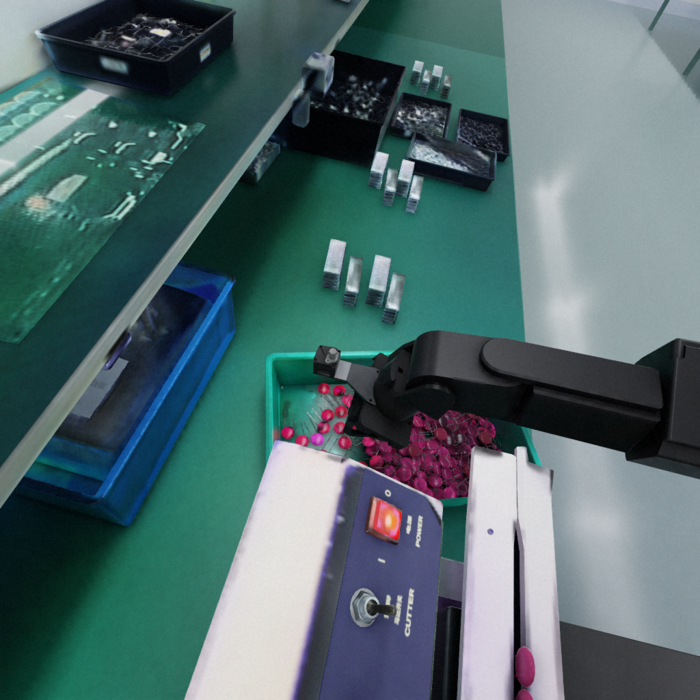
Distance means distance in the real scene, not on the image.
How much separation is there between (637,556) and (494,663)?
138.1 centimetres

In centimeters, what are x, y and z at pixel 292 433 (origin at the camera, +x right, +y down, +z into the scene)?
(-8.3, 12.1, 60.5)

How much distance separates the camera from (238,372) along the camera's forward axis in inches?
26.17

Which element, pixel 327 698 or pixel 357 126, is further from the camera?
pixel 357 126

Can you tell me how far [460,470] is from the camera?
23.57 inches

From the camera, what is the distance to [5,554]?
48.2cm

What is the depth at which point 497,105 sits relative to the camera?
1.42 m

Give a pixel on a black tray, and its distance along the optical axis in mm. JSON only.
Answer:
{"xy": [85, 58], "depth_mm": 522}

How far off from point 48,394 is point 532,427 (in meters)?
0.40

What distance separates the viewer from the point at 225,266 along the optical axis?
0.80 meters

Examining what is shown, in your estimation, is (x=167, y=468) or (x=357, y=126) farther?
(x=357, y=126)

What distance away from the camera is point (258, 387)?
653 millimetres

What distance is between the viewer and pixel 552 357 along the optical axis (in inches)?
14.97

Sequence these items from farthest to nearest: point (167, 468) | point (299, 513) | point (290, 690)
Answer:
point (167, 468) > point (299, 513) > point (290, 690)

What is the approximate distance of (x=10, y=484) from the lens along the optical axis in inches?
10.31

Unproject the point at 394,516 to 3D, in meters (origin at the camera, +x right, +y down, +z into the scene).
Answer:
(0.029, 0.108, 0.271)

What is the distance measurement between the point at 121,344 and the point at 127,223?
0.408 ft

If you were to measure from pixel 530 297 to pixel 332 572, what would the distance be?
1950 millimetres

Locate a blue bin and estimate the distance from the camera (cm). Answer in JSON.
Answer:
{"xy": [126, 471], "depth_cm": 46.3}
